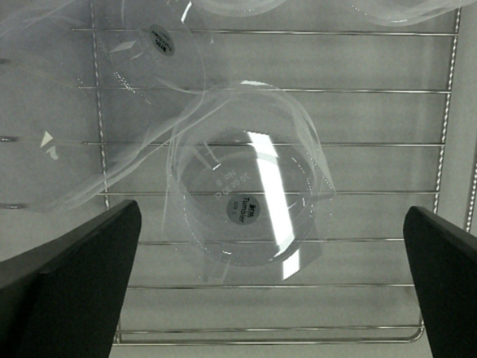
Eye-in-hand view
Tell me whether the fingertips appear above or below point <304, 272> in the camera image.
Above.
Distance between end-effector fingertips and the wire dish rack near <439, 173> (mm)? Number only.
159
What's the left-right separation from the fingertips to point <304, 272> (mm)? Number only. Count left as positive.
-25
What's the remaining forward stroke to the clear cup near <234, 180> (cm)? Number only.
2.2
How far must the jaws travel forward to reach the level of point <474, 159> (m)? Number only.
0.071
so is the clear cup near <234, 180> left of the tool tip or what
Yes.
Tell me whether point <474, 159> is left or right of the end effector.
right
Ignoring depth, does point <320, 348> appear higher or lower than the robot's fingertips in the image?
Lower.
